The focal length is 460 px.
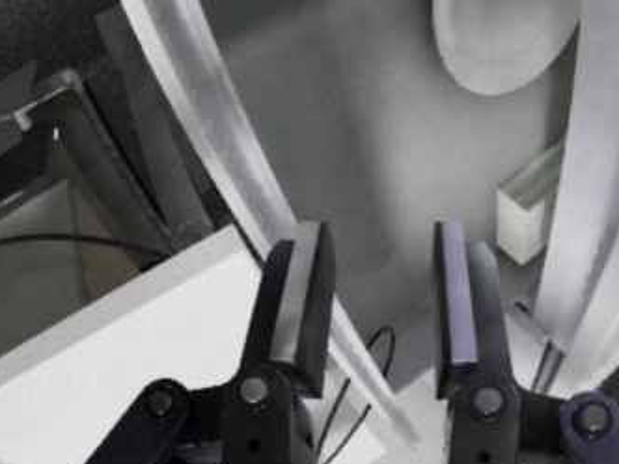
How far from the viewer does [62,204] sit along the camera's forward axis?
458 millimetres

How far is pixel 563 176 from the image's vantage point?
330 mm

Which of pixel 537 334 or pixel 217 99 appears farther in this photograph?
pixel 537 334

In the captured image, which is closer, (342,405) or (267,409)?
(267,409)

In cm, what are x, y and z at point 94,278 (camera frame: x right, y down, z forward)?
(-21.5, 5.2, 42.5)

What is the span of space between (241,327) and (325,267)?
0.233 m

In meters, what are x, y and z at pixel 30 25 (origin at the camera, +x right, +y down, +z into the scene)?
(-0.564, -0.356, 0.720)

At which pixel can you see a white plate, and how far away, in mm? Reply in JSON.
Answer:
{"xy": [493, 17], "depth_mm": 302}

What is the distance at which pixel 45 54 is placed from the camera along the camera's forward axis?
77.2 cm

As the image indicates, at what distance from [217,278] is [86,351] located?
0.334ft

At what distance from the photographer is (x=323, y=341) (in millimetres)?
103

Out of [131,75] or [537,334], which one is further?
[131,75]

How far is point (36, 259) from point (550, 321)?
575 millimetres

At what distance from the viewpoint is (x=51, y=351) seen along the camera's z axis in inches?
10.32

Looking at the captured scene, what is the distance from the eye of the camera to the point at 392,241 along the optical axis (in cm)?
43.1

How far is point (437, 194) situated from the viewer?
1.374ft

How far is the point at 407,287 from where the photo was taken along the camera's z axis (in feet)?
1.648

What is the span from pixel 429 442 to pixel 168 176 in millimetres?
1542
